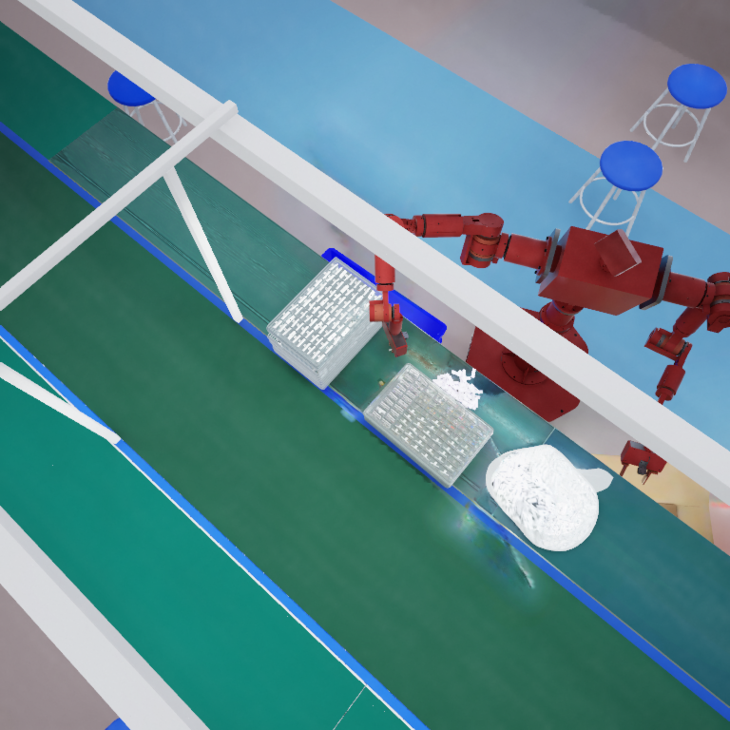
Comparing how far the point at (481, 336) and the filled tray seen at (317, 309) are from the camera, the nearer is the filled tray seen at (317, 309).
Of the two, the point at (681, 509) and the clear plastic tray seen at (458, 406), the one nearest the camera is the clear plastic tray seen at (458, 406).
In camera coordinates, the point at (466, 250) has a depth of 1.88 metres.
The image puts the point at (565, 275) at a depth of 1.75 metres.
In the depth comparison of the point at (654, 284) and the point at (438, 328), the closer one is the point at (654, 284).
